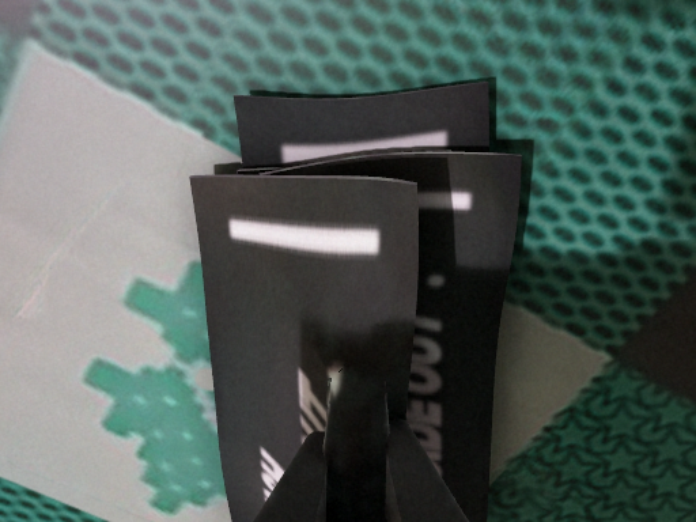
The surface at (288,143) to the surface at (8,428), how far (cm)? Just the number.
9.1

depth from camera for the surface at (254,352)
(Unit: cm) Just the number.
12.4

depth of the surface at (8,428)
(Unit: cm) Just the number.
15.4

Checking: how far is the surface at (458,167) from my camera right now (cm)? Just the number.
11.2

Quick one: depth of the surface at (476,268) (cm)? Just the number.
12.0

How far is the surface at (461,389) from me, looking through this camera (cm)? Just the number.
13.4

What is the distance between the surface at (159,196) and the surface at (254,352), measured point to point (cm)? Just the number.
3.2

